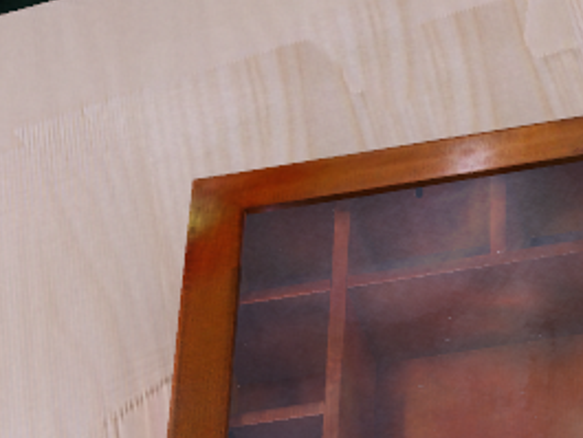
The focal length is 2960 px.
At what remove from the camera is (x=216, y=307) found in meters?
1.195

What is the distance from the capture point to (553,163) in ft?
3.952

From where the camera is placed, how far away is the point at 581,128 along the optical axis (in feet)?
3.969

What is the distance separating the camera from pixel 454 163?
121.6cm

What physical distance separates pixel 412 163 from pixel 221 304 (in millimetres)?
101

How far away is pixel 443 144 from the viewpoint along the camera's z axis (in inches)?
48.26

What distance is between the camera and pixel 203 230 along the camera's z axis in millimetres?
1229

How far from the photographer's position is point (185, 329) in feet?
3.908

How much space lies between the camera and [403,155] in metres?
1.228

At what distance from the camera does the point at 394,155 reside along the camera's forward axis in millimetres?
1229

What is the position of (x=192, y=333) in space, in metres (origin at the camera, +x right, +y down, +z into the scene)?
(-0.040, 0.046, 1.188)

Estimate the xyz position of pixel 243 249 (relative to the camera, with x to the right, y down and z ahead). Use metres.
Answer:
(-0.020, 0.013, 1.219)

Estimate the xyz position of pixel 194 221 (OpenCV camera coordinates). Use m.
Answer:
(-0.040, 0.001, 1.234)
